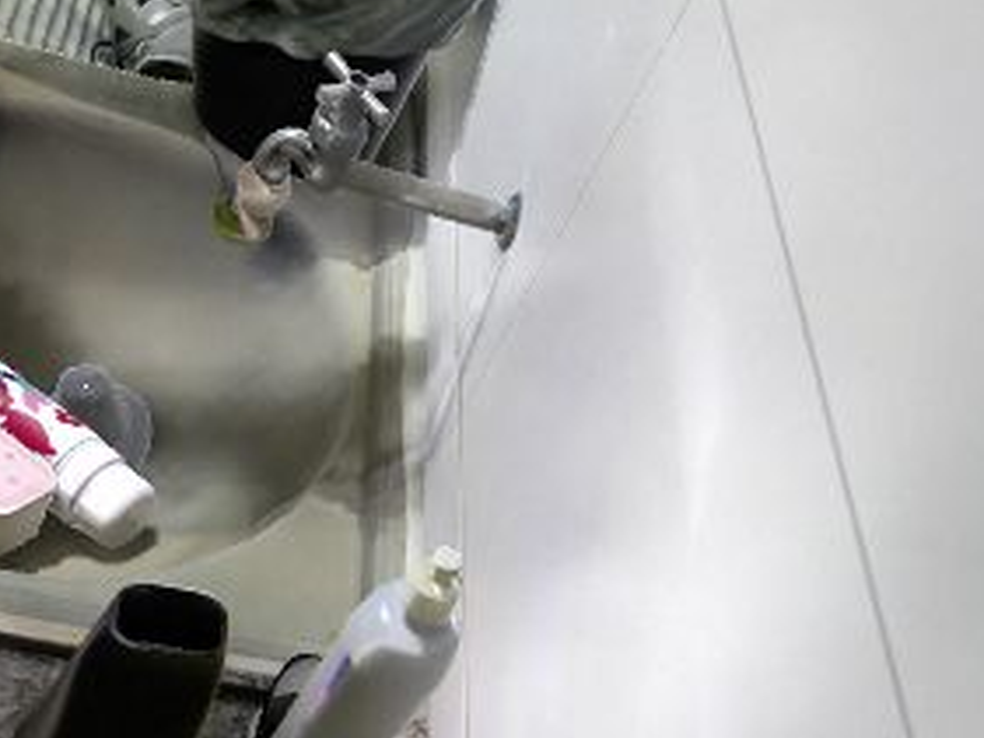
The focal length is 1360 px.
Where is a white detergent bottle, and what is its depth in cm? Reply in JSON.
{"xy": [376, 676], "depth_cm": 66.1}
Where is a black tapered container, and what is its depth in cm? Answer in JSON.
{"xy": [134, 715], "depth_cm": 66.9}
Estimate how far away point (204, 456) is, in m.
1.14
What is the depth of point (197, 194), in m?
1.17
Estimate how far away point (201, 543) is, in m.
1.05
